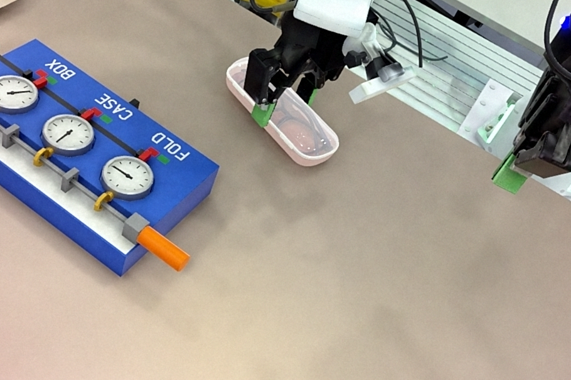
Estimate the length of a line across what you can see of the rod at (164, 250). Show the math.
Real size ≈ 4.8 cm
Endpoints: (140, 232), (185, 265)
Size in the image = sqrt((185 - 140)^2 + (265 - 232)^2) = 56 px
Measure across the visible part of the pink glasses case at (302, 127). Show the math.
Real size ≈ 5.6 cm
Endpoints: (282, 148), (316, 114)
Size in the image = sqrt((316 - 282)^2 + (148 - 114)^2) = 48 px
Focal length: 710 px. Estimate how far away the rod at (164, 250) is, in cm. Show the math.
Distance = focal length * real size / size in the image = 710 * 4.8 / 56 = 60.9 cm
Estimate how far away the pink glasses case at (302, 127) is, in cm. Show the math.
Distance = focal length * real size / size in the image = 710 * 5.6 / 48 = 82.8 cm
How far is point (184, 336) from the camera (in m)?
0.61
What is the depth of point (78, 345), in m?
0.57
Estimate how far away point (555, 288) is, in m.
0.78
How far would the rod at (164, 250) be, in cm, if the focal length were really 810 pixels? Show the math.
Distance = focal length * real size / size in the image = 810 * 4.8 / 56 = 69.4 cm
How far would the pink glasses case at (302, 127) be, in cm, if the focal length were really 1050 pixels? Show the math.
Distance = focal length * real size / size in the image = 1050 * 5.6 / 48 = 122.5 cm
